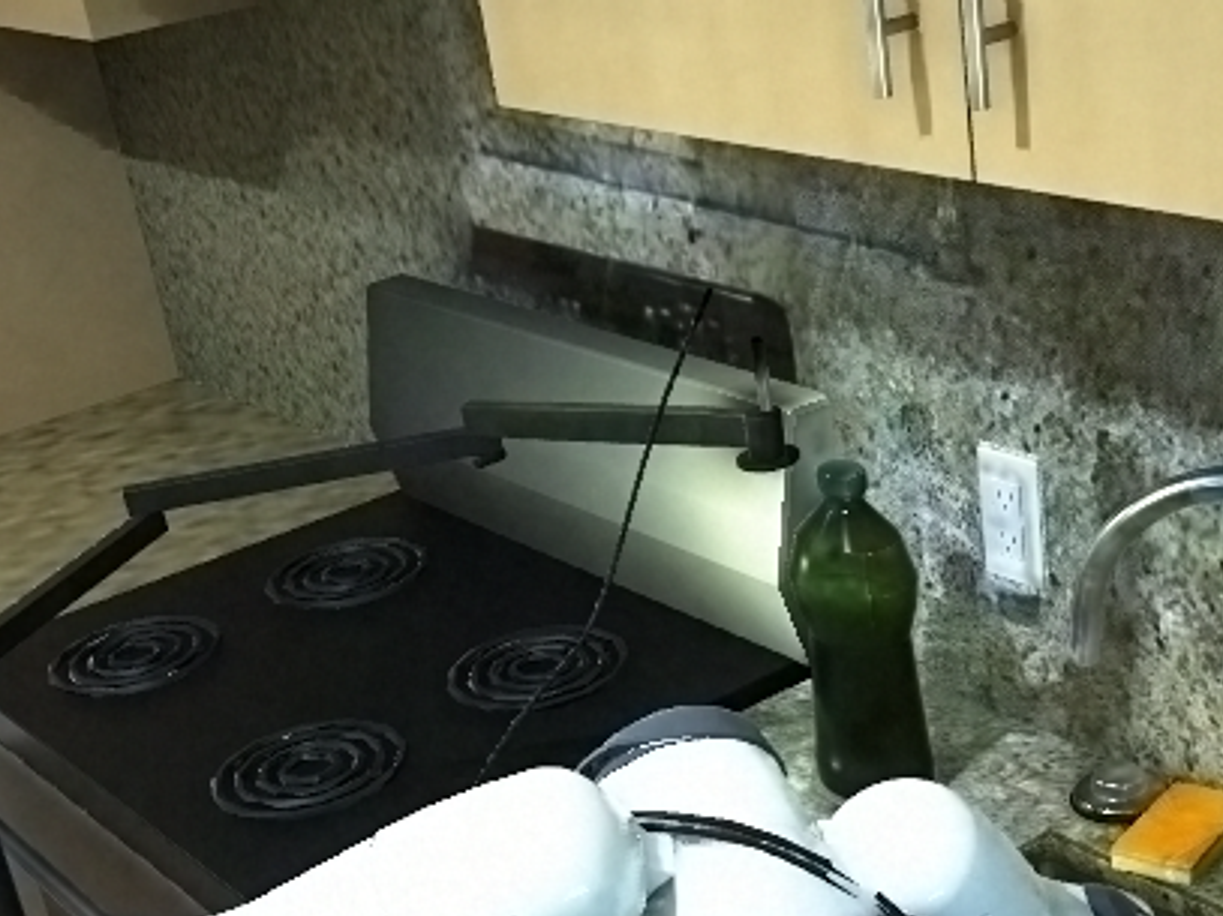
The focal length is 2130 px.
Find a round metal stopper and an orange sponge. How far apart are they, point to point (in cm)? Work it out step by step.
Round metal stopper: pixel (1116, 800), depth: about 171.4 cm
Orange sponge: pixel (1188, 824), depth: about 166.0 cm
Gap in the image plane: about 5.1 cm
Depth gap = 171.4 - 166.0 = 5.4 cm
Straight-line distance = sqrt(gap in the image plane^2 + depth gap^2) = sqrt(5.1^2 + 5.4^2) = 7.4 cm
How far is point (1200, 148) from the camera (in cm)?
109.4
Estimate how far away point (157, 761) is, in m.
1.981
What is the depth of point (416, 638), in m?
2.159
